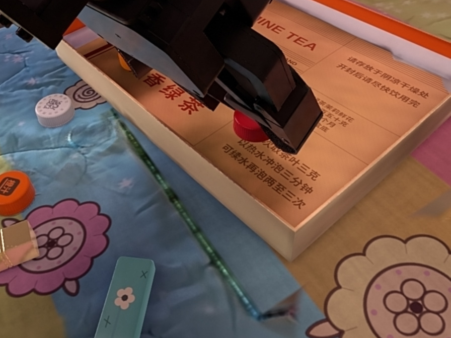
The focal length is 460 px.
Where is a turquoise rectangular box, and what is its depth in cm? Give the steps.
Location: (128, 287)
Endpoints: (102, 309), (143, 319)
Size in pixels = √((143 - 102)² + (319 - 309)²) = 42 px
Physical size ≈ 2.3 cm
Distance from the camera = focal length · physical size / size in pixels = 460 · 2.3 / 42 = 25.2 cm
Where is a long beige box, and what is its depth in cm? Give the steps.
Location: (19, 237)
Endpoints: (10, 225), (24, 261)
Size in pixels = √((24 - 10)² + (261 - 225)²) = 39 px
Physical size ≈ 2.4 cm
Distance from the camera = focal length · physical size / size in pixels = 460 · 2.4 / 39 = 28.3 cm
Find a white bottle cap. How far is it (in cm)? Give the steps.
Location: (60, 115)
Endpoints: (37, 116), (72, 104)
Size in pixels = √((72 - 37)² + (116 - 104)²) = 37 px
Physical size ≈ 3.0 cm
Distance from the camera = focal length · physical size / size in pixels = 460 · 3.0 / 37 = 37.3 cm
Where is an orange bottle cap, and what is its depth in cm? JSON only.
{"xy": [14, 196], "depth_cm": 31.5}
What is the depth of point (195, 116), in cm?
37.5
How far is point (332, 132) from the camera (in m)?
0.352
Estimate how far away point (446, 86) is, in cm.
38.6
